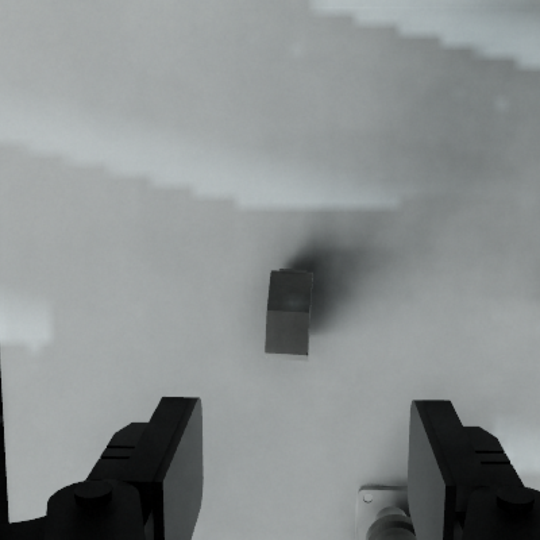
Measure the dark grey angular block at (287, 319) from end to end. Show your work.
Physical size ≈ 2.2 cm
Opposite edges: (285, 360), (291, 268)
Apparent size = sqrt((291 - 285)^2 + (360 - 268)^2) = 92 px
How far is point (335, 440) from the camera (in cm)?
21.5
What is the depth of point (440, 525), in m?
0.122
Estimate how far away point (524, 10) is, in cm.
19.4
